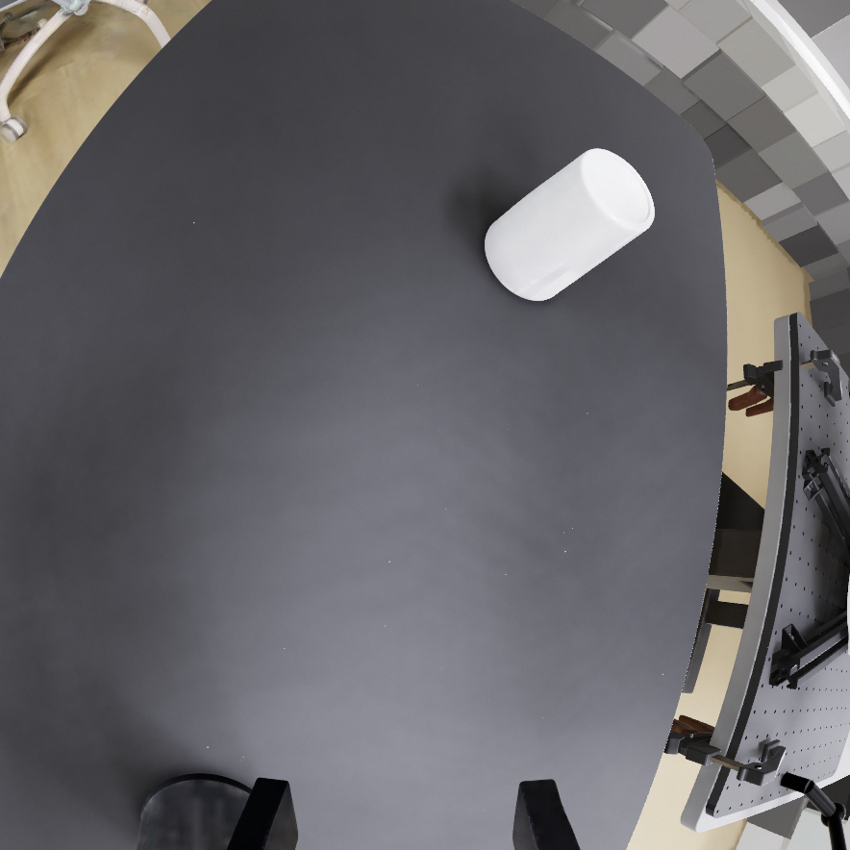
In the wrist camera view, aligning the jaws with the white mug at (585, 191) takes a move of 4.5 inches right and 9.7 inches up.
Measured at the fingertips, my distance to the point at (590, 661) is 13.6 inches.
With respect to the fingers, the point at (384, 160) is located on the left.
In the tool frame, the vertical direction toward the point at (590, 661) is down.
